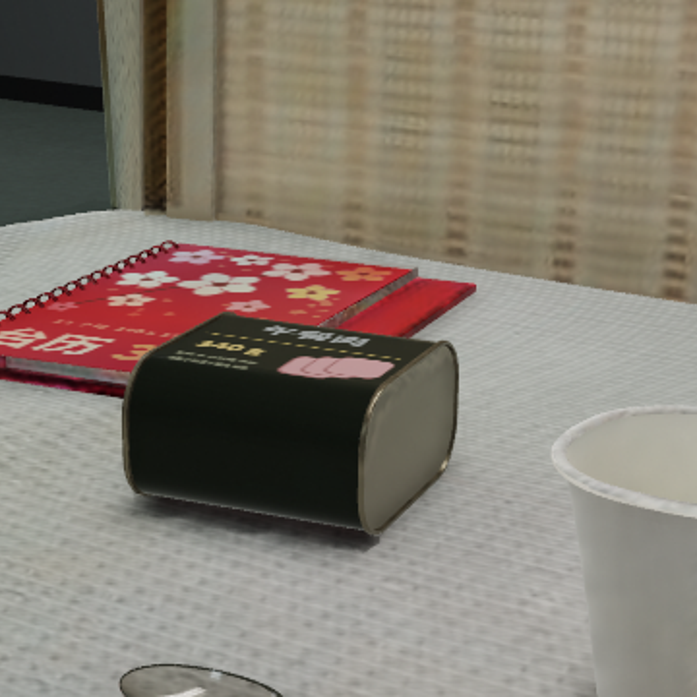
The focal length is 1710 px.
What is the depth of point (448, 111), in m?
0.95
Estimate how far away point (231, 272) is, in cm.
85.1
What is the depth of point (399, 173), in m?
0.97
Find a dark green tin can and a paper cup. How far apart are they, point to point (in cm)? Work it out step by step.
Dark green tin can: at (351, 397), depth ≈ 55.3 cm
Paper cup: at (670, 546), depth ≈ 40.3 cm
Gap across the image ≈ 9.3 cm
Depth gap = 55.3 − 40.3 = 15.0 cm
Total distance = √(gap across the image² + depth gap²) = √(9.3² + 15.0²) = 17.6 cm
